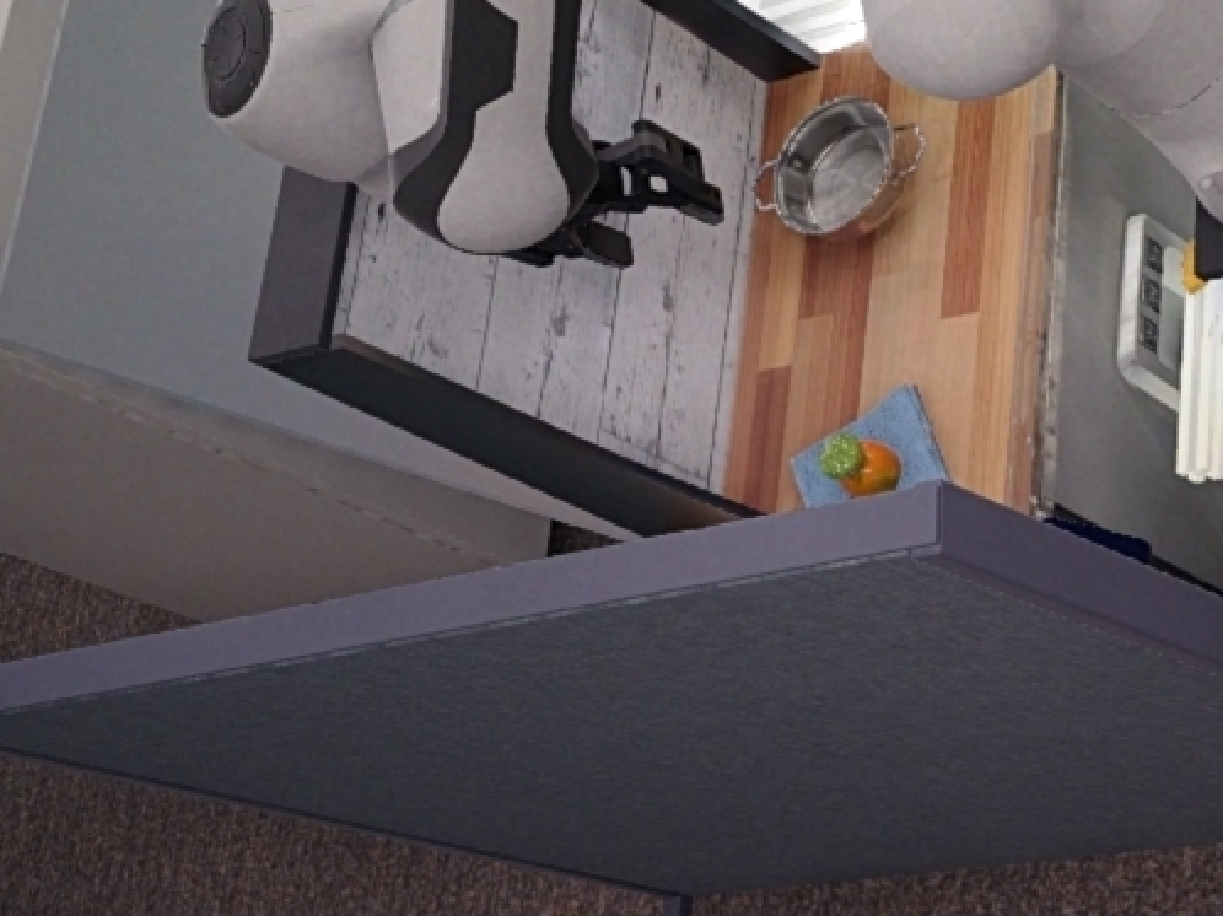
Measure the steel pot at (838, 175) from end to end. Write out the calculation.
True size: about 9.7 cm
Endpoints: (801, 233), (877, 105)
Size in pixels = sqrt((877 - 801)^2 + (233 - 105)^2) = 149 px
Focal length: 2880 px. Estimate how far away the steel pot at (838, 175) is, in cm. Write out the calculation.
Distance from the camera = focal length * true size / size in pixels = 2880 * 9.7 / 149 = 187.5 cm
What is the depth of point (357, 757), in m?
1.941
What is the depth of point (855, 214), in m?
1.855
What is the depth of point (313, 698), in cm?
177.6
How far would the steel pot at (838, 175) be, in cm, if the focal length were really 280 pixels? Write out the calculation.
Distance from the camera = focal length * true size / size in pixels = 280 * 9.7 / 149 = 18.2 cm
